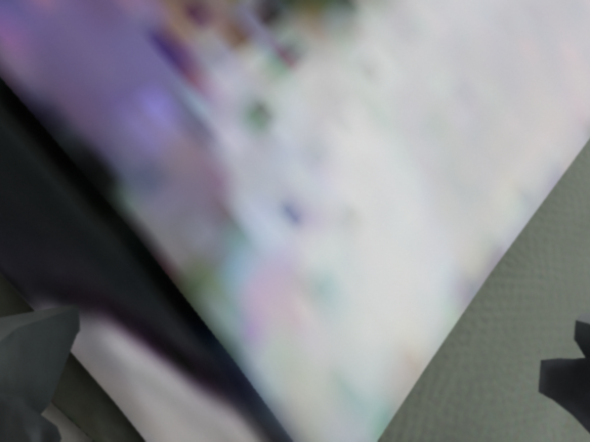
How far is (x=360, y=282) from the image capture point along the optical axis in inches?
5.46

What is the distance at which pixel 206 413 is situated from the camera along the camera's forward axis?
0.458 feet

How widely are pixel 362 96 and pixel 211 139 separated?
0.04 m

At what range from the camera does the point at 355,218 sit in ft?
0.47

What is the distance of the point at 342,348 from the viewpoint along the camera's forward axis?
0.433ft

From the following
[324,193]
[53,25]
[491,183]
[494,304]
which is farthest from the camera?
[494,304]

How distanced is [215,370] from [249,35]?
0.06 m

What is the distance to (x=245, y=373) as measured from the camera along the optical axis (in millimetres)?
121

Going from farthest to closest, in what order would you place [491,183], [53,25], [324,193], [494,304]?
[494,304] → [491,183] → [324,193] → [53,25]

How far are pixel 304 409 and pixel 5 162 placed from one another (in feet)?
0.20

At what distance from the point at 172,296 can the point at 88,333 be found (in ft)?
0.14

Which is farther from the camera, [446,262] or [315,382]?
[446,262]

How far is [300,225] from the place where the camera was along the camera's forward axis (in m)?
0.14

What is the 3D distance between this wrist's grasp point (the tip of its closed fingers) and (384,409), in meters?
0.01

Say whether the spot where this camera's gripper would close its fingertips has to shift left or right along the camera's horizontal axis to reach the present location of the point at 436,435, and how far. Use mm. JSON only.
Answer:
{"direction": "right", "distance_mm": 31}

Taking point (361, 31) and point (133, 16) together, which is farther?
point (361, 31)

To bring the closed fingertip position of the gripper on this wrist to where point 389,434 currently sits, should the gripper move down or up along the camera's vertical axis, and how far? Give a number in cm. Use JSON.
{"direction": "down", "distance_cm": 2.9}

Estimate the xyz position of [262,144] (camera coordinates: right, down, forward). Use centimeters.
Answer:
(-0.5, -1.3, 13.7)

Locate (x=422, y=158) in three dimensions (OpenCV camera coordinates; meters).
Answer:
(0.024, -0.012, 0.156)

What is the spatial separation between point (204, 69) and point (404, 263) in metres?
0.05

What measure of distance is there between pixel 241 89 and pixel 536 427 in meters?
0.13

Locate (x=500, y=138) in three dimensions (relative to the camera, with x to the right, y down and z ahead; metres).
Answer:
(0.041, -0.017, 0.166)

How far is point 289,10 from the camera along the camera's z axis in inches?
5.94

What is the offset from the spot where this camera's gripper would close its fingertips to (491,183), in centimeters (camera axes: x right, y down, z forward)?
(3.5, -2.9, 3.0)

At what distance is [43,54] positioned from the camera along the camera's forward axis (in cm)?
11.6

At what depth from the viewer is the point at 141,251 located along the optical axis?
118 millimetres
